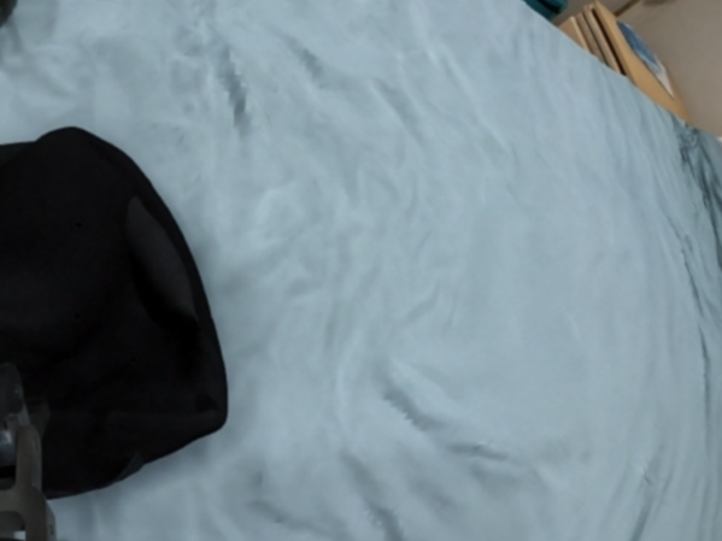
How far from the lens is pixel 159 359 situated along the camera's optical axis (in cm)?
24.7

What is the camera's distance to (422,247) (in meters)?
0.389

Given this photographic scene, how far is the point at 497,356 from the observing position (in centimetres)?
41.5

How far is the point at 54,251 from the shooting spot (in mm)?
208

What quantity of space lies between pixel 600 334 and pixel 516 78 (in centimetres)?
33.1

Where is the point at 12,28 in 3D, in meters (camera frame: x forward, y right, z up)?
(0.265, -0.243, 0.182)

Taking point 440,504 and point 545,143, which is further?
point 545,143

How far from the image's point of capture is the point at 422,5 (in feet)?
1.799

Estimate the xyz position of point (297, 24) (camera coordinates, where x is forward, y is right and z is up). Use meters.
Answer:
(0.440, -0.055, 0.240)

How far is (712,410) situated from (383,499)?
738 mm

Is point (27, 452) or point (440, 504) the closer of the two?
point (27, 452)

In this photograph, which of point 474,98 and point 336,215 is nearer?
point 336,215

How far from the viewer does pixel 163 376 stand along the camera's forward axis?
0.786 ft

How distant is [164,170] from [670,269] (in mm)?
749

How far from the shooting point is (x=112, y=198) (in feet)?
0.807

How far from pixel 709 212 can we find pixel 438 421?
96.0 cm

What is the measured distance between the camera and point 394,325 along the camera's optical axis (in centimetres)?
36.0
